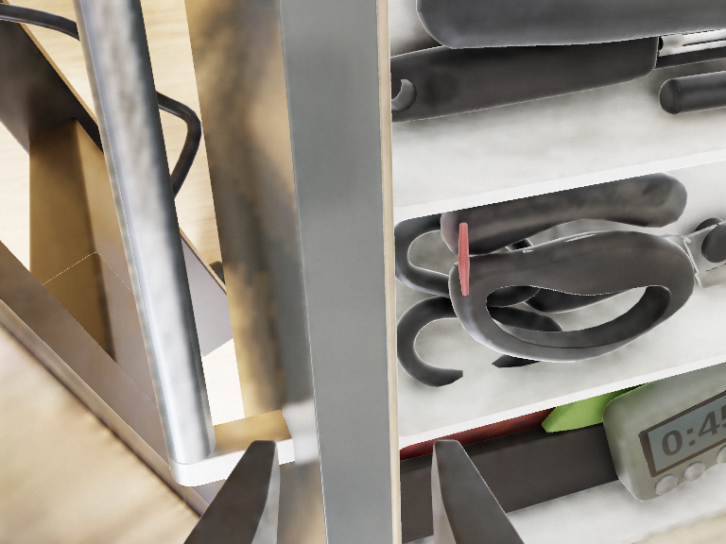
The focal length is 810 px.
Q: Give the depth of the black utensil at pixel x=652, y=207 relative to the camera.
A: 29.7 cm
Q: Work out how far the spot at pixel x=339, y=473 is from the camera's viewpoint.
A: 20.4 cm
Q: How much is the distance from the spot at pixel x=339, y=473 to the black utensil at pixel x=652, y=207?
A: 16.4 cm
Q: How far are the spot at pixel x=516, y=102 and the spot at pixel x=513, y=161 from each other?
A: 2.4 cm
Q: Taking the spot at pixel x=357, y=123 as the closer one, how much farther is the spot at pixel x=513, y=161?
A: 11.2 cm
